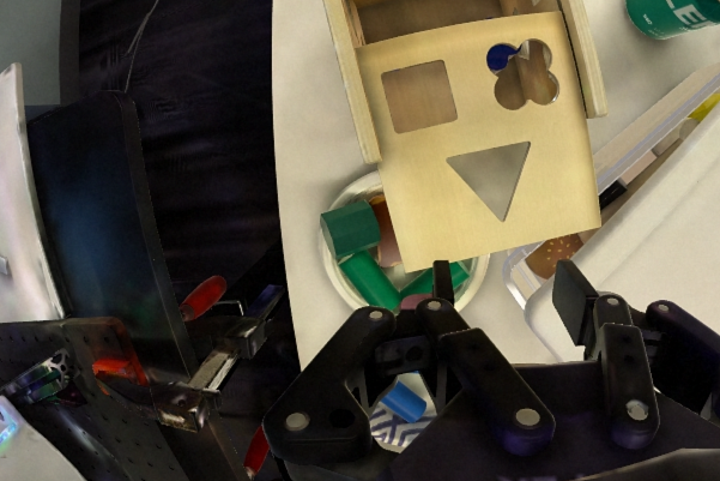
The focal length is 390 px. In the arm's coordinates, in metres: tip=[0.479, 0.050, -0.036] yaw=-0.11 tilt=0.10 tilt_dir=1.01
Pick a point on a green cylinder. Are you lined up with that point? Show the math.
Green cylinder: at (369, 272)
Where the gripper would land: (480, 242)
Gap right in the image ≈ -0.076 m
Gap up in the image ≈ -0.055 m
Image right, in the arm's axes = (cos(yaw), sin(yaw)) = (cos(-0.11), sin(-0.11)) = (0.994, -0.110)
Image up, in the arm's axes = (-sin(yaw), cos(yaw)) = (0.110, 0.994)
Move = gap right × image right + gap up × image up = -0.076 × (0.994, -0.110) + (-0.055) × (0.110, 0.994) = (-0.082, -0.046) m
New position = tip + move = (0.479, 0.050) + (-0.082, -0.046) = (0.397, 0.004) m
Length of the move = √((-0.082)² + (-0.046)²) = 0.094 m
Lined up (within 0.02 m)? 0.094 ≥ 0.02, so no
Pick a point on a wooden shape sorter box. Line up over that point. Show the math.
Wooden shape sorter box: at (428, 14)
Where the gripper would land: (480, 242)
Gap right in the image ≈ -0.023 m
Gap up in the image ≈ 0.166 m
Image right, in the arm's axes = (cos(yaw), sin(yaw)) = (cos(-0.11), sin(-0.11)) = (0.994, -0.110)
Image up, in the arm's axes = (-sin(yaw), cos(yaw)) = (0.110, 0.994)
Move = gap right × image right + gap up × image up = -0.023 × (0.994, -0.110) + 0.166 × (0.110, 0.994) = (-0.005, 0.168) m
New position = tip + move = (0.479, 0.050) + (-0.005, 0.168) = (0.474, 0.218) m
Length of the move = √((-0.005)² + 0.168²) = 0.168 m
Lined up before moving (within 0.02 m)? 0.168 ≥ 0.02, so no
